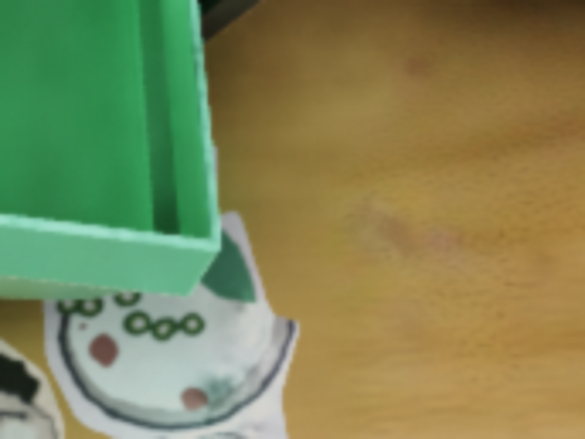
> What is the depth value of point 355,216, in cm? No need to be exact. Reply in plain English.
28 centimetres from the camera.
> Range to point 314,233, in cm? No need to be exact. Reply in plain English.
28 centimetres, roughly.
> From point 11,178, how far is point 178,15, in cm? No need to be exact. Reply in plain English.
They're about 4 centimetres apart.
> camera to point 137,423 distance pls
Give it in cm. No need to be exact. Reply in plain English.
26 centimetres or so.
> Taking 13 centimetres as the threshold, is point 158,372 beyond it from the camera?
Yes
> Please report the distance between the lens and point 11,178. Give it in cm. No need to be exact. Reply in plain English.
Around 28 centimetres.
